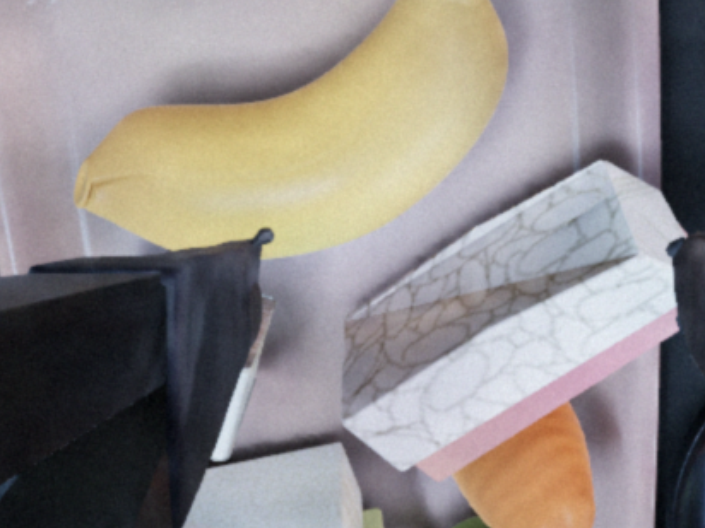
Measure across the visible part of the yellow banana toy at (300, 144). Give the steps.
Actual span ~ 8.4 cm
Endpoints: (137, 234), (504, 34)
Span in pixels = sqrt((504 - 137)**2 + (234 - 34)**2) = 418 px
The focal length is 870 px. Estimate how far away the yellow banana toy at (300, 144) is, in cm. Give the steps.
Depth = focal length * actual span / span in pixels = 870 * 8.4 / 418 = 17.5 cm
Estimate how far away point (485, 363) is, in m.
0.171
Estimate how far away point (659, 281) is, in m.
0.163
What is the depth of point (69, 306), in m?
0.056
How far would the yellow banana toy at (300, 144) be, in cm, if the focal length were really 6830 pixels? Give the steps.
Depth = focal length * actual span / span in pixels = 6830 * 8.4 / 418 = 137.3 cm
